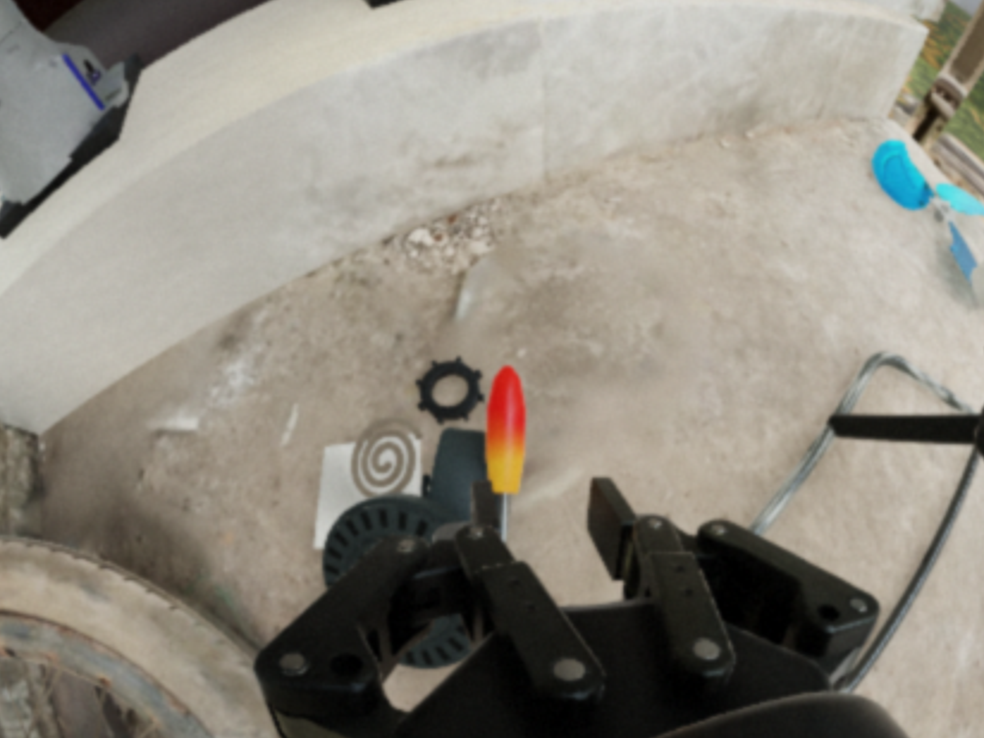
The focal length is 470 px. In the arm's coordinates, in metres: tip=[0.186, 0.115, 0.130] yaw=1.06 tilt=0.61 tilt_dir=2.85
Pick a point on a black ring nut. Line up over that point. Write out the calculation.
Black ring nut: pixel (464, 411)
Spot straight below the gripper: (536, 534)
Error right in the picture ≈ -0.048 m
Error up in the picture ≈ 0.089 m
Picture right, in the arm's axes = (cos(yaw), sin(yaw)) = (cos(1.06), sin(1.06)) = (0.489, 0.872)
Picture up, in the arm's axes = (-sin(yaw), cos(yaw)) = (-0.872, 0.489)
Move = error right × picture right + error up × picture up = -0.048 × (0.489, 0.872) + 0.089 × (-0.872, 0.489) = (-0.101, 0.002) m
Target = tip + move = (0.186, 0.115) + (-0.101, 0.002) = (0.085, 0.117) m
Length of the move = √((-0.101)² + 0.002²) = 0.101 m
Lined up to begin with (within 0.02 m)? 0.101 ≥ 0.02, so no
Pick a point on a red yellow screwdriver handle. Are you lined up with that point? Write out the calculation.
Red yellow screwdriver handle: pixel (512, 426)
Spot straight below the gripper: (536, 534)
Error right in the picture ≈ -0.012 m
Error up in the picture ≈ 0.058 m
Picture right, in the arm's axes = (cos(yaw), sin(yaw)) = (cos(1.06), sin(1.06)) = (0.489, 0.872)
Picture up, in the arm's axes = (-sin(yaw), cos(yaw)) = (-0.872, 0.489)
Move = error right × picture right + error up × picture up = -0.012 × (0.489, 0.872) + 0.058 × (-0.872, 0.489) = (-0.056, 0.018) m
Target = tip + move = (0.186, 0.115) + (-0.056, 0.018) = (0.130, 0.133) m
Length of the move = √((-0.056)² + 0.018²) = 0.059 m
Lined up (within 0.02 m)? 0.059 ≥ 0.02, so no
